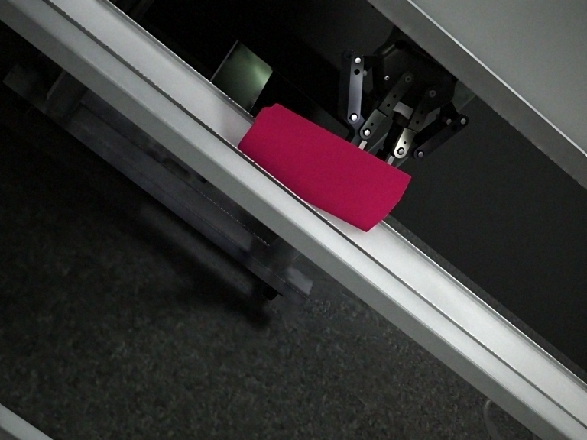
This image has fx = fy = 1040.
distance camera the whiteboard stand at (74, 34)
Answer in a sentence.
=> I'd say 0.81 m.
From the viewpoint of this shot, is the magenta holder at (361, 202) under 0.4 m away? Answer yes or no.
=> No
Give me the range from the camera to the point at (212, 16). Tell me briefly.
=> Somewhere near 1.89 m.
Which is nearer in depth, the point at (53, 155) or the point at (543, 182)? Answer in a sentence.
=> The point at (53, 155) is the nearer one.
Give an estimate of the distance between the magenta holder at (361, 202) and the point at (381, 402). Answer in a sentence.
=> I'd say 0.97 m.
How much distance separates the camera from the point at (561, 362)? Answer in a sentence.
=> It's about 2.22 m away.
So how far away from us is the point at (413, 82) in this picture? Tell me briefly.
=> 0.91 m from the camera.
